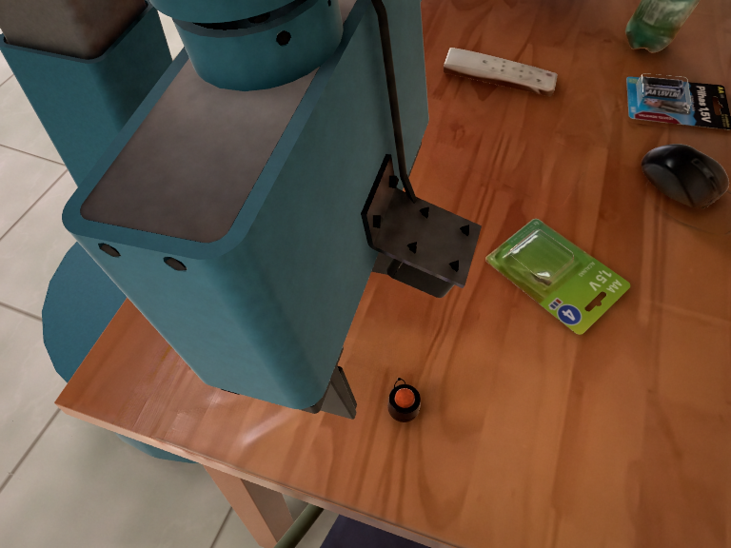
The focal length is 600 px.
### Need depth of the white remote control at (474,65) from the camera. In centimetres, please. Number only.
76

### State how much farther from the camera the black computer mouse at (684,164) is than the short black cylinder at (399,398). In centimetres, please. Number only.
15

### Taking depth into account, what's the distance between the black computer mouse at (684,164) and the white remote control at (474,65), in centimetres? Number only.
28

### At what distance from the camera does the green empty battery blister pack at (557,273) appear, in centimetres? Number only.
58

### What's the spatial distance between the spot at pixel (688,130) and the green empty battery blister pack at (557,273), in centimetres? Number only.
30

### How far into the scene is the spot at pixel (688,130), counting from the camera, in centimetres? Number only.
71

